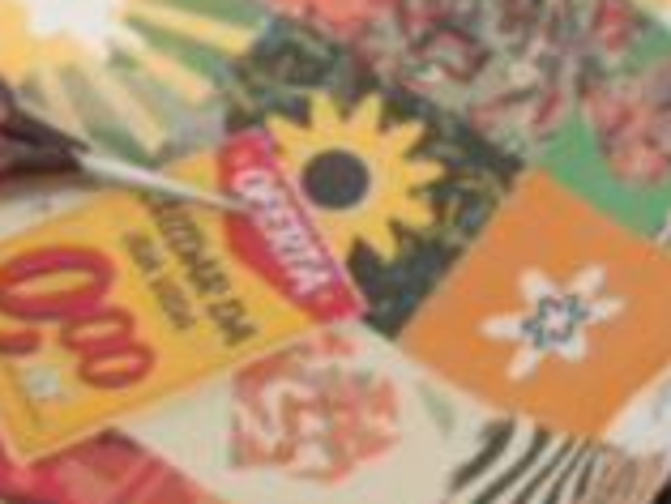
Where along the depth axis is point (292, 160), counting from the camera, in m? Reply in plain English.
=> Around 2.1 meters.
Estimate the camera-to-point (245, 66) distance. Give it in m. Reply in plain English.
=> It's 2.1 meters away.
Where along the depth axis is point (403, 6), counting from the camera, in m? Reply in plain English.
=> About 2.2 meters.
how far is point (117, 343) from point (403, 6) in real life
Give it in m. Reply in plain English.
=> roughly 0.2 meters
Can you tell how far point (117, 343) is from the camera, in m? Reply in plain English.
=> That's 2.1 meters.
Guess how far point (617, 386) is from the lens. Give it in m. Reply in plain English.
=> Maybe 2.0 meters.
